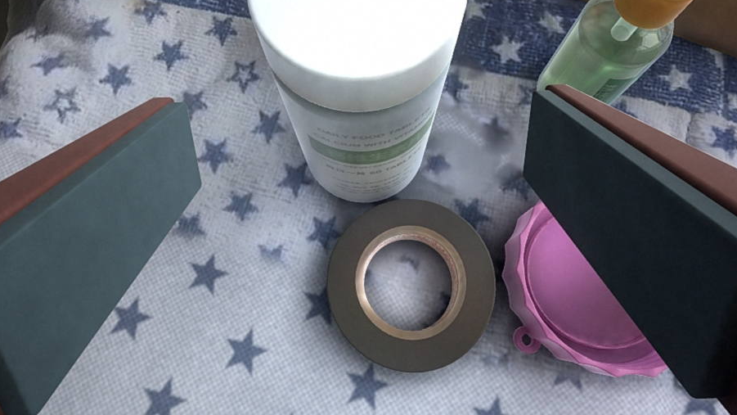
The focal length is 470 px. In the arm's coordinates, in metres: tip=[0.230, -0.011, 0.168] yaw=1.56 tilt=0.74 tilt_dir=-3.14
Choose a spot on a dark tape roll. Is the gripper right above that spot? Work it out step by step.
Dark tape roll: at (383, 217)
Where the gripper would land: (366, 211)
Offset right in the picture ≈ 0.006 m
Offset up in the picture ≈ -0.006 m
Picture right, in the arm's axes = (cos(yaw), sin(yaw)) = (cos(1.56), sin(1.56)) = (0.011, 1.000)
Picture up, in the arm's axes = (-sin(yaw), cos(yaw)) = (-1.000, 0.011)
Move = offset right × picture right + offset up × picture up = 0.006 × (0.011, 1.000) + (-0.006) × (-1.000, 0.011) = (0.006, 0.006) m
Goal = tip + move = (0.230, -0.011) + (0.006, 0.006) = (0.236, -0.005) m
Length of the move = √(0.006² + 0.006²) = 0.008 m
Lined up (within 0.02 m)? 0.008 < 0.02, so yes
